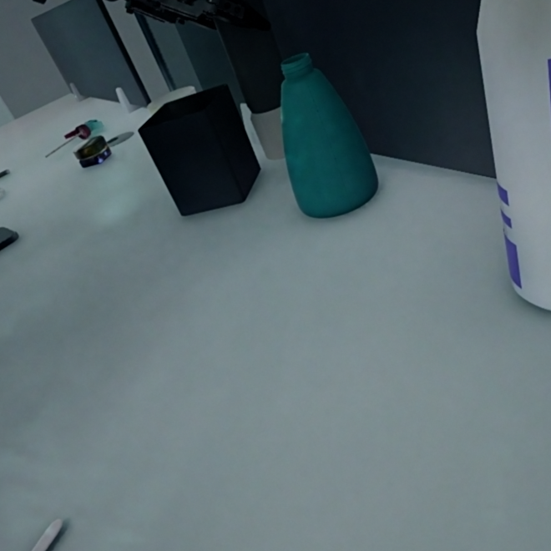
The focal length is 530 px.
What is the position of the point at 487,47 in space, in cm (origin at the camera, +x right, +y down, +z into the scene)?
(9.9, -10.7, 24.9)

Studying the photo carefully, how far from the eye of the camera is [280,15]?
21.57 inches

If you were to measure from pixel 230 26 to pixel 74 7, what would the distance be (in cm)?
85.7

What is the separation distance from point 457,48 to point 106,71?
1066 millimetres

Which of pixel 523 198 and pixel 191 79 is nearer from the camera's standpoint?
pixel 523 198

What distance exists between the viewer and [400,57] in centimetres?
44.1

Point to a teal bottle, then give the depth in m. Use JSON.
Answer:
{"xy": [337, 156], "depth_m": 0.471}

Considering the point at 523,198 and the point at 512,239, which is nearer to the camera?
the point at 523,198

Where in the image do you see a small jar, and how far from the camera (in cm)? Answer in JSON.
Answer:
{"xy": [93, 148], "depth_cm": 95.1}

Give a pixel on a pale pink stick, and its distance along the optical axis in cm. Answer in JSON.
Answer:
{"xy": [49, 537], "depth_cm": 30.3}

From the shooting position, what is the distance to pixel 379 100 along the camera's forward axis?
49.4 centimetres

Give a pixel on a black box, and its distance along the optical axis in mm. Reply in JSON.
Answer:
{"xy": [192, 156], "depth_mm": 579}

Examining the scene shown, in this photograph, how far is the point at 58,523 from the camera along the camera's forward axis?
31.0cm

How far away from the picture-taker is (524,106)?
24.8 cm

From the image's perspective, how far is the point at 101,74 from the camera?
1.316 meters

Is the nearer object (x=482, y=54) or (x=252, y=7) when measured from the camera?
(x=482, y=54)

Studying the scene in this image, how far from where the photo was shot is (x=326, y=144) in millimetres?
466

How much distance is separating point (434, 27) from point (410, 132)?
10.3cm

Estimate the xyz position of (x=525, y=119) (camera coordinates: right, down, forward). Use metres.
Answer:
(0.118, -0.074, 0.251)

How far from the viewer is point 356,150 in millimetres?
479

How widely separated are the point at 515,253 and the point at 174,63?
79.86 inches
